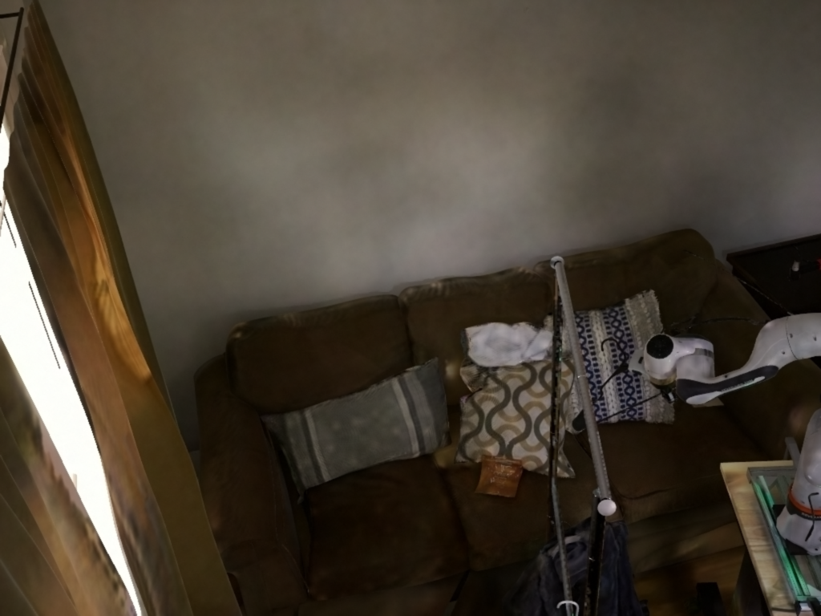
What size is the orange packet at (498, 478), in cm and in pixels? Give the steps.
Real size ≈ 13.5 cm
Endpoints: (480, 476), (518, 481)
Size in pixels = √((518 − 480)² + (481 − 476)²) = 38 px
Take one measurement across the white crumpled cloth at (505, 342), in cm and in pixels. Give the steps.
Real size ≈ 15.9 cm
Endpoints: (505, 323), (507, 366)
Size in pixels = √((507 − 505)² + (366 − 323)²) = 43 px
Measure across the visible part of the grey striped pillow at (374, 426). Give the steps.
Real size ≈ 60.7 cm
Endpoints: (285, 457), (446, 403)
Size in pixels = √((446 − 285)² + (457 − 403)²) = 170 px
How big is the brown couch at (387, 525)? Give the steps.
Real size ≈ 50.5 cm
Endpoints: (310, 538), (456, 514)
Size in pixels = √((456 − 310)² + (538 − 514)²) = 148 px
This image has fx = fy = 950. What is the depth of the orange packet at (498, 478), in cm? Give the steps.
Distance from the camera = focal length × real size / size in pixels = 950 × 13.5 / 38 = 337.5 cm
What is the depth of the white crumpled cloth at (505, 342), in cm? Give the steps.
Distance from the camera = focal length × real size / size in pixels = 950 × 15.9 / 43 = 351.3 cm
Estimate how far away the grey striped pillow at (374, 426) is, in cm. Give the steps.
Distance from the camera = focal length × real size / size in pixels = 950 × 60.7 / 170 = 339.2 cm
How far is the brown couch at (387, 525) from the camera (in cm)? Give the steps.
Distance from the camera = focal length × real size / size in pixels = 950 × 50.5 / 148 = 324.2 cm
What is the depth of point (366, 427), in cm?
337.0
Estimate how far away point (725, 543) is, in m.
3.527
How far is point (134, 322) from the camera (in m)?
2.470
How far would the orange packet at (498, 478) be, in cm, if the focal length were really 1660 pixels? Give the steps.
Distance from the camera = focal length × real size / size in pixels = 1660 × 13.5 / 38 = 589.7 cm
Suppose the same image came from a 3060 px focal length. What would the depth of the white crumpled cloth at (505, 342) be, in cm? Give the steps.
Distance from the camera = focal length × real size / size in pixels = 3060 × 15.9 / 43 = 1131.5 cm
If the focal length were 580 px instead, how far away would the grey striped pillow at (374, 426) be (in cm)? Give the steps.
Distance from the camera = focal length × real size / size in pixels = 580 × 60.7 / 170 = 207.1 cm
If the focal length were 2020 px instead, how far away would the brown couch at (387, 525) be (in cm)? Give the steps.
Distance from the camera = focal length × real size / size in pixels = 2020 × 50.5 / 148 = 689.3 cm
